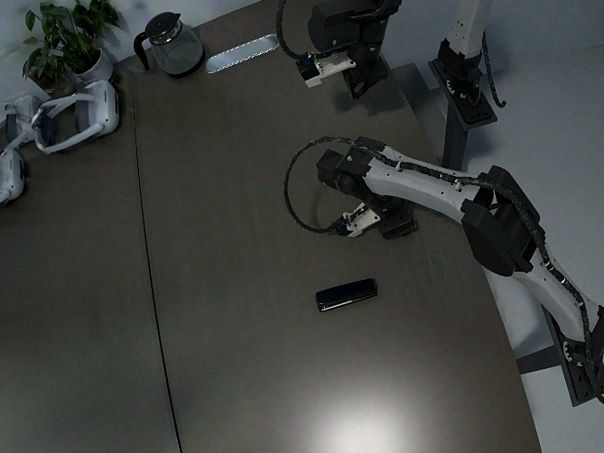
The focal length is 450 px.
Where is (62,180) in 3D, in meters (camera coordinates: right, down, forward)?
(-0.693, -0.140, 1.178)

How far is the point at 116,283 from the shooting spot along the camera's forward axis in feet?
3.31

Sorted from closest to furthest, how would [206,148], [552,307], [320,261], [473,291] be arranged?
[552,307], [473,291], [320,261], [206,148]

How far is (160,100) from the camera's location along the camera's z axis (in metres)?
1.19

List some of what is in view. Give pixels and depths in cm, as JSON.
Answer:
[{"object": "white vr headset", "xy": [93, 106], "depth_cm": 113.6}, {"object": "glass kettle", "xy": [162, 32], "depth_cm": 106.0}, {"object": "potted green plant", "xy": [93, 61], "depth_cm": 118.7}]

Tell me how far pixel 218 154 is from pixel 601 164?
1548mm

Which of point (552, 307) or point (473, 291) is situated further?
point (473, 291)

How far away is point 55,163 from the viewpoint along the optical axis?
121.2 cm

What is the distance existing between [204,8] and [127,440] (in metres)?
1.20

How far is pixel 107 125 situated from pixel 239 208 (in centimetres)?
47.5

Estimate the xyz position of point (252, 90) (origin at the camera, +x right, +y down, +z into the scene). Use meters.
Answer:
(-0.126, -0.353, 1.128)

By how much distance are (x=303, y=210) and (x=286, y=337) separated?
27.2 centimetres

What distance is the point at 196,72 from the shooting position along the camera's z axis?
3.944 feet

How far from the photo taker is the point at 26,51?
45.06 inches

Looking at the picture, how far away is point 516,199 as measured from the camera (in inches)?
20.69

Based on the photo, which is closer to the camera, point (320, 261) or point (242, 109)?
point (320, 261)

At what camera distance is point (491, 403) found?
74.3 cm

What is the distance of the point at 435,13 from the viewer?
1.47 metres
